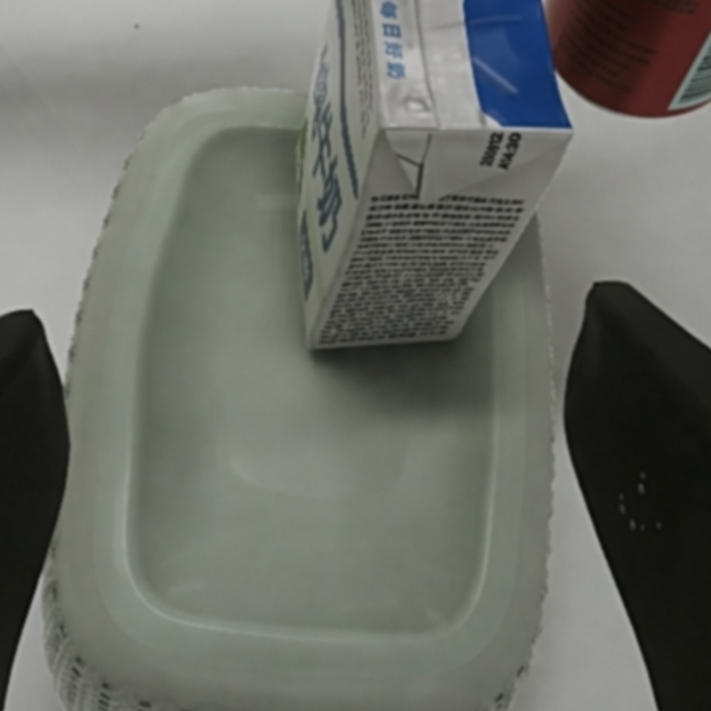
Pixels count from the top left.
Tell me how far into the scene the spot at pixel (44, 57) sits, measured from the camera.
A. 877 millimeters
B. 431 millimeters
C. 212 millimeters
B
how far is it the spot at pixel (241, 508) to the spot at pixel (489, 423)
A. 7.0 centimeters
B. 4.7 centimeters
A
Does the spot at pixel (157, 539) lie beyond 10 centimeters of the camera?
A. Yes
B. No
A
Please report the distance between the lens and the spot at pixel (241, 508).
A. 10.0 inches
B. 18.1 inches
A
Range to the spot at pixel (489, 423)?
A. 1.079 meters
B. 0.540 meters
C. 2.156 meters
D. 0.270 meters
D
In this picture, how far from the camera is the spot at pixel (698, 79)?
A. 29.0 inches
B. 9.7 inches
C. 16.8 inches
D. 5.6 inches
B
